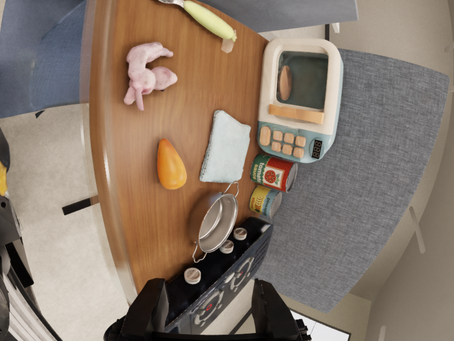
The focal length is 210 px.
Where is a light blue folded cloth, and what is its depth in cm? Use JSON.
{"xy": [226, 138], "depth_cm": 32.0}
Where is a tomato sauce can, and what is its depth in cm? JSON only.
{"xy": [261, 172], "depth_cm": 42.3}
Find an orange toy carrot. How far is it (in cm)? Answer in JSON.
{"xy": [177, 172], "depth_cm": 22.6}
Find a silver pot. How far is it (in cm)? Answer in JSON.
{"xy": [212, 221], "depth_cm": 37.4}
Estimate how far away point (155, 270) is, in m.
0.29
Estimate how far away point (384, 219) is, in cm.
35.9
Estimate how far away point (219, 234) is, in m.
0.37
